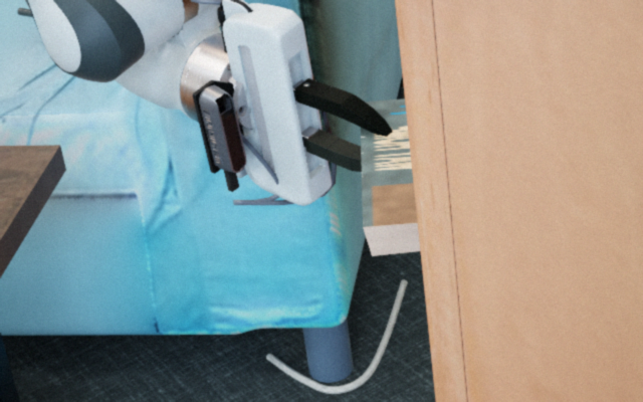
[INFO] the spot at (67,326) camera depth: 2.0 meters
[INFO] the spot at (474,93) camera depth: 0.8 meters
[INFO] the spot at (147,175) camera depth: 1.9 meters
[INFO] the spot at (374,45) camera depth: 2.1 meters
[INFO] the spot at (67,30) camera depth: 1.3 meters
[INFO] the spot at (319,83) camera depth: 1.4 meters
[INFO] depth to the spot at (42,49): 2.0 meters
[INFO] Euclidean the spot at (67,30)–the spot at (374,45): 0.8 meters
